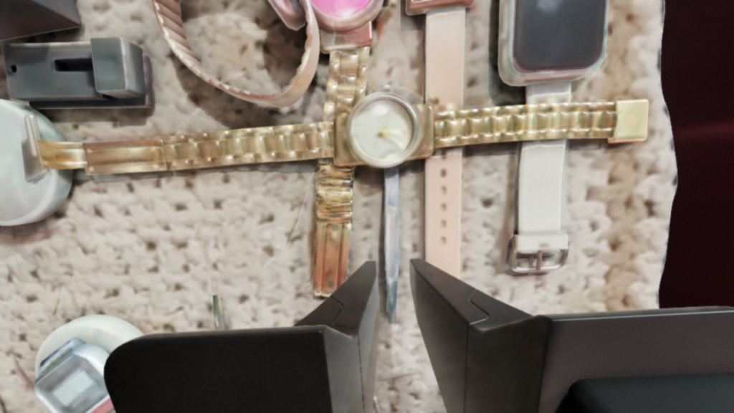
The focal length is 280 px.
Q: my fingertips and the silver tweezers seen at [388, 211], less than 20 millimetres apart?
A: no
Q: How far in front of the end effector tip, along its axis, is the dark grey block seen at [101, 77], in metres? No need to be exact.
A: about 0.03 metres
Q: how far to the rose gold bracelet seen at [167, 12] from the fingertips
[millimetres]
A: about 137 millimetres
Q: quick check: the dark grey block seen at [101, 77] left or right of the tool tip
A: left
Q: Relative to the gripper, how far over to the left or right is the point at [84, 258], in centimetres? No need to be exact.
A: left 15 centimetres
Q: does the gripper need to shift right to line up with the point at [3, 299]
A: no
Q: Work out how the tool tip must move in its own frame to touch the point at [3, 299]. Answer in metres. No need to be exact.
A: left 0.19 metres, down 0.03 metres and forward 0.03 metres
